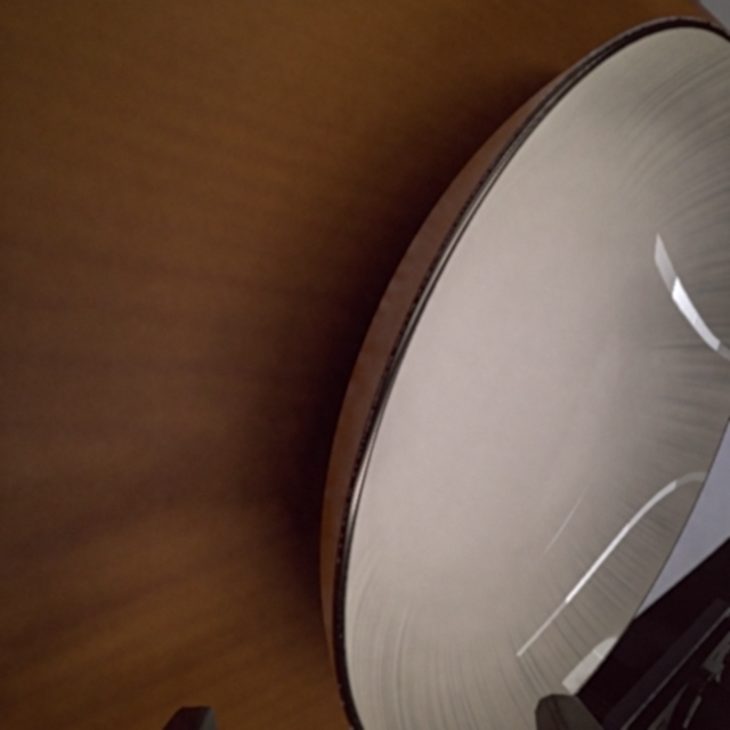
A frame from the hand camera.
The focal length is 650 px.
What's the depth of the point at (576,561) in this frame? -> 21cm
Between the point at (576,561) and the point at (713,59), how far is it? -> 15cm
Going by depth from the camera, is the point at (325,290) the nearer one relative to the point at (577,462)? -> Yep
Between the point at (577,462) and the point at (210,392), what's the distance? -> 14cm
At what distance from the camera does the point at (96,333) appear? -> 9cm
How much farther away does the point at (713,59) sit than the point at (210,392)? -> 3cm
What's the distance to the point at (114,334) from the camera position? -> 9cm
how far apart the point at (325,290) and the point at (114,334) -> 4cm
